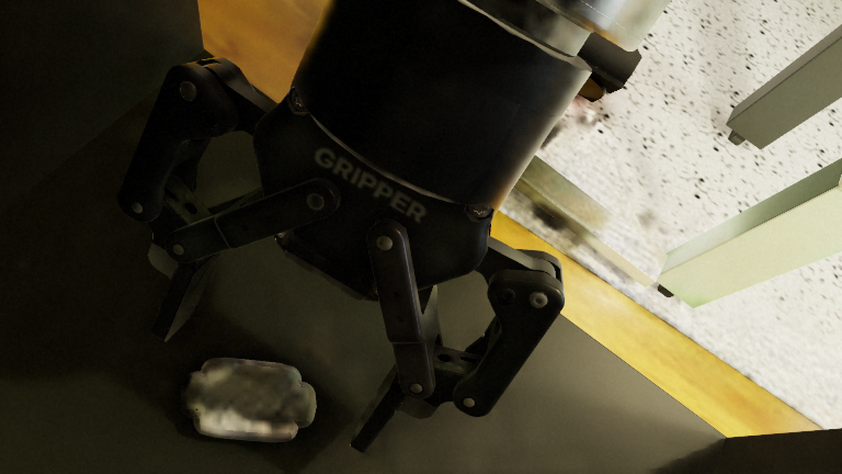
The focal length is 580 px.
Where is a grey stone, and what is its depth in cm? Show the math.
Pixel: (247, 412)
Endpoints: (181, 393), (316, 406)
Span in the image = sqrt((316 - 181)^2 + (406 - 393)^2) = 136 px
Actual span ≈ 5.4 cm
Distance from the camera = focal length * actual span / span in the image = 580 * 5.4 / 136 = 23.0 cm
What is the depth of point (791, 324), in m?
1.261
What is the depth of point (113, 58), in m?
0.248
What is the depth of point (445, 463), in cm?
25.8
